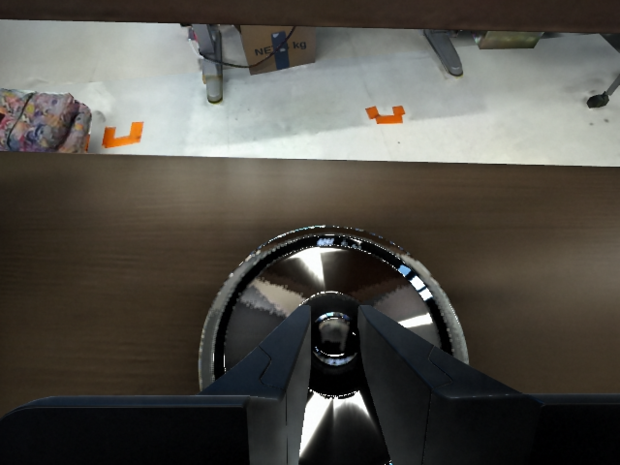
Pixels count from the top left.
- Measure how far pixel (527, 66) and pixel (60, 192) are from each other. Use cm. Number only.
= 182.9
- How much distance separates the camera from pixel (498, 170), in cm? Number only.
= 20.3
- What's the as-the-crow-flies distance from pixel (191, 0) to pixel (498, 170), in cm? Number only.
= 20.6
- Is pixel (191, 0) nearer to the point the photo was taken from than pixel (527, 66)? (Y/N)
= Y
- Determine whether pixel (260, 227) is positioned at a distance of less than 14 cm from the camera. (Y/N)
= N
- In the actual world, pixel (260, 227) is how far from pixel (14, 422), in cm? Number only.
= 15.2
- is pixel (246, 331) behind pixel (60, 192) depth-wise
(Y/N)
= N
